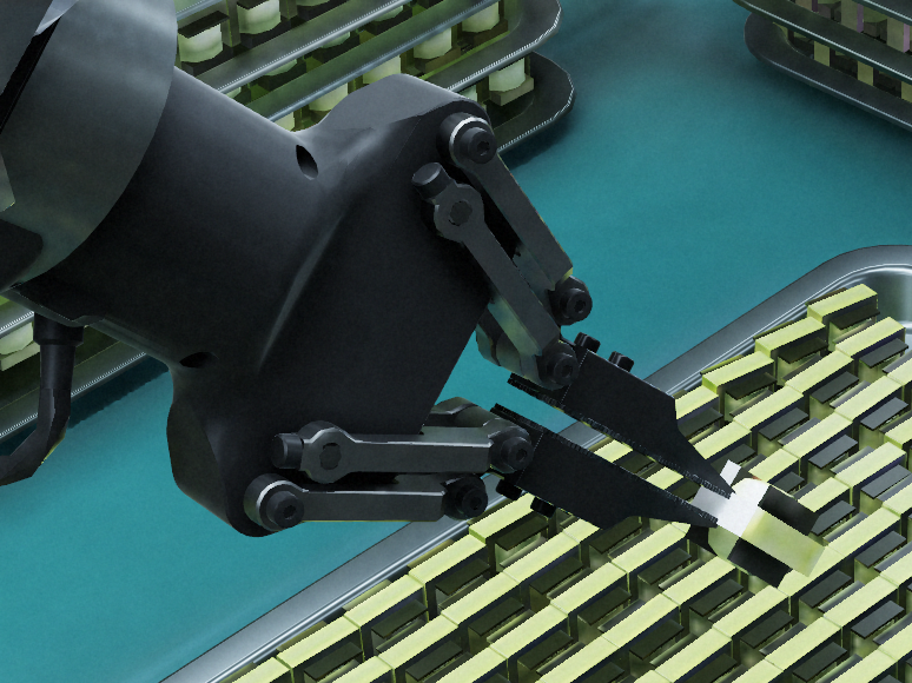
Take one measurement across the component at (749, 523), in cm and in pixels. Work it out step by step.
Real span ≈ 3.0 cm
Endpoints: (697, 493), (817, 562)
Apparent span = √((817 - 697)² + (562 - 493)²) = 138 px
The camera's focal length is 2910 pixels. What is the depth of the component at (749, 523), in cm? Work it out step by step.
Distance = focal length × real span / apparent span = 2910 × 3.0 / 138 = 63.3 cm
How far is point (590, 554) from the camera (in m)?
0.874
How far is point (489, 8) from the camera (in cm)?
105.5
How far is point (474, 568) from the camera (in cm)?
86.3
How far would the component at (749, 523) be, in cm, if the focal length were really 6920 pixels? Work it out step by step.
Distance = focal length × real span / apparent span = 6920 × 3.0 / 138 = 150.4 cm
